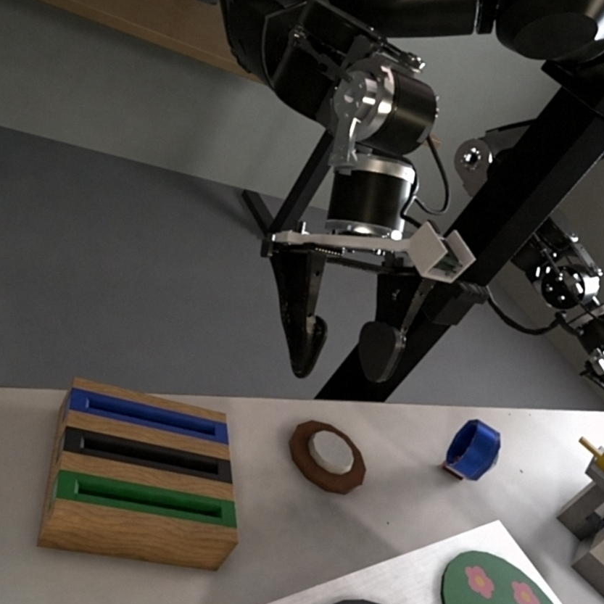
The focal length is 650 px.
Q: i need the depth for the blue octagonal cylinder at pixel [472, 445]
Tell me briefly.
A: The blue octagonal cylinder at pixel [472, 445] sits about 70.8 cm away.
Q: If you measured straight from the spot at pixel [489, 507] to the rack at pixel [157, 449] with a ruler, what would you get? Tell me briefly.
A: Estimated: 41.4 cm.
Q: Which is further into the scene, the spot at pixel [489, 507] or the rack at pixel [157, 449]? Tell me briefly.
A: The spot at pixel [489, 507] is deeper.
